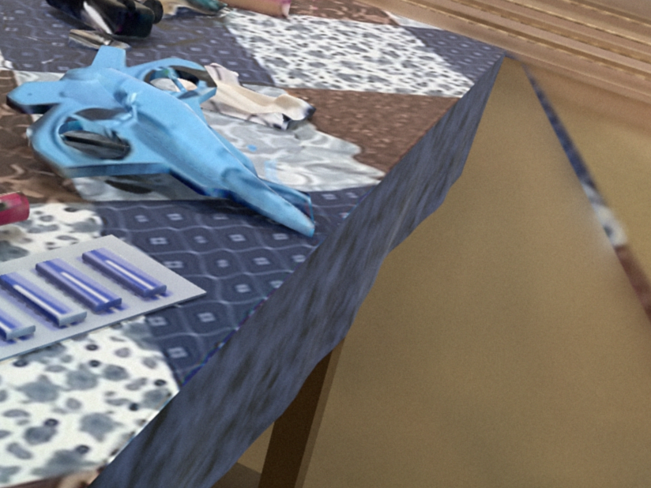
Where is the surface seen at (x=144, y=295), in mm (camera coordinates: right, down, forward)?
(-91, 26, 476)

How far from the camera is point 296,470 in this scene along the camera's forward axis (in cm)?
126.1

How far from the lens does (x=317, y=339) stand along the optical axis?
0.701m

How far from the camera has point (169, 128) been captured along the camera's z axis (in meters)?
0.578

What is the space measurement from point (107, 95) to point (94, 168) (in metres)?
0.071

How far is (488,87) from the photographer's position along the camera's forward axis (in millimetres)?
1060

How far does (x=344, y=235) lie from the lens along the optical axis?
25.05 inches

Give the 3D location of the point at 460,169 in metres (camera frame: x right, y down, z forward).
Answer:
(0.160, -0.089, 1.123)

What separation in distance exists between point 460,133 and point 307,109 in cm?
29.2

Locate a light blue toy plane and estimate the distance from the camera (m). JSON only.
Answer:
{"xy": [202, 160], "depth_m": 0.575}

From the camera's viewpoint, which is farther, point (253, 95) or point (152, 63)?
point (253, 95)

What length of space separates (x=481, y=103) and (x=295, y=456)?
526 mm

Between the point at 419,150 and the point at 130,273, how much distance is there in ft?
1.177

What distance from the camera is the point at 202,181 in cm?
57.2

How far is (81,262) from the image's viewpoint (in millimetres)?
494

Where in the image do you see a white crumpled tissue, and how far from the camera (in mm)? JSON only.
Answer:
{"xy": [266, 114], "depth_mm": 716}

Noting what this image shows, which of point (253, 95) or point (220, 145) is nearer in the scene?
point (220, 145)

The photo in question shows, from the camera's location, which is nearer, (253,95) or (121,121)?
(121,121)

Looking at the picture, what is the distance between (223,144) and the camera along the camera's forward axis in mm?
598
